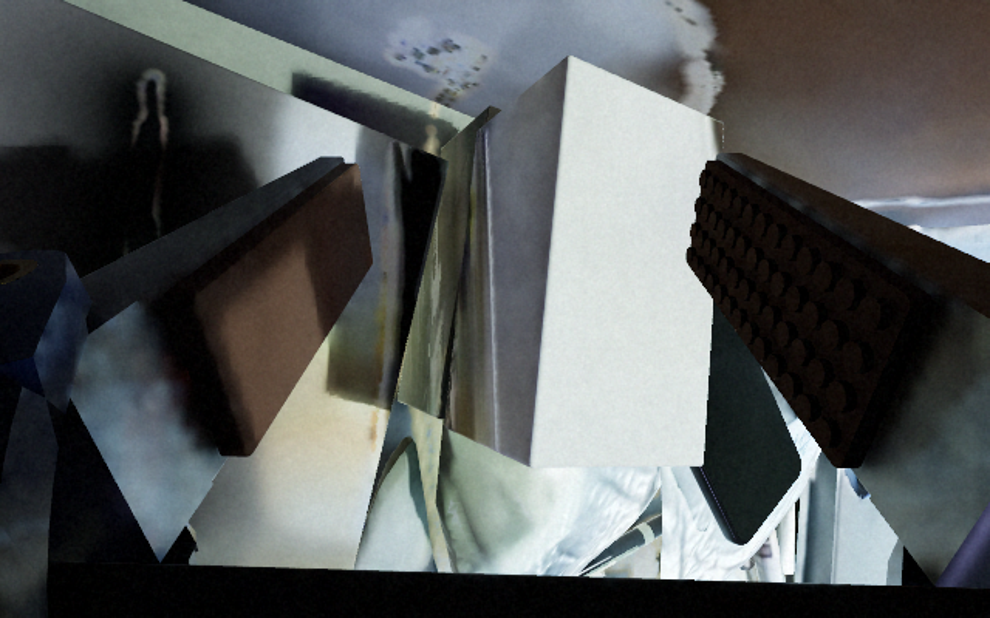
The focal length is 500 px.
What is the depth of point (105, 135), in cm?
15.9
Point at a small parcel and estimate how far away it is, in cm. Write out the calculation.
Position in the image: (570, 286)
Edge pixels: (572, 468), (597, 68)
Size in the image = sqrt((597 - 572)**2 + (468 - 68)**2) = 401 px
Actual size ~ 11.9 cm
Distance from the camera = focal length * actual size / size in the image = 500 * 11.9 / 401 = 14.8 cm
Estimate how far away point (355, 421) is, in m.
0.191
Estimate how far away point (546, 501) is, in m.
0.207
